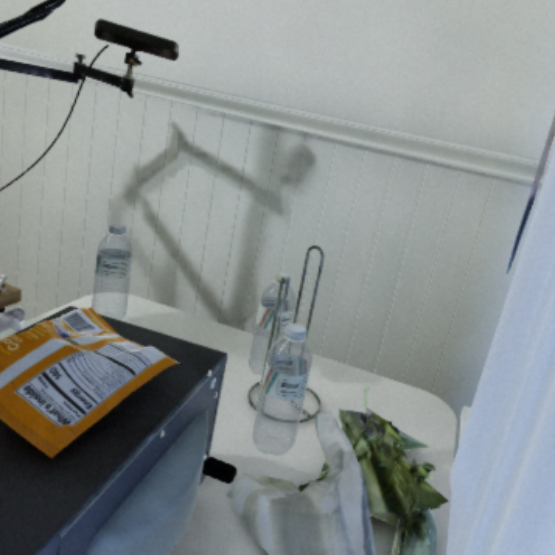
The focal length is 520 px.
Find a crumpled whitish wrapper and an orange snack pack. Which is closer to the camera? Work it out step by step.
Crumpled whitish wrapper: pixel (265, 501), depth: about 62.3 cm
Orange snack pack: pixel (50, 401), depth: about 42.8 cm
Comparison: 42.8 < 62.3
Closer: orange snack pack
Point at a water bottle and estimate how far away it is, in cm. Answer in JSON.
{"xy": [104, 299], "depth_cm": 99.9}
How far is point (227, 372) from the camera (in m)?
0.94
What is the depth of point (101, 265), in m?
0.98
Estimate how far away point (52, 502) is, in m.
0.36
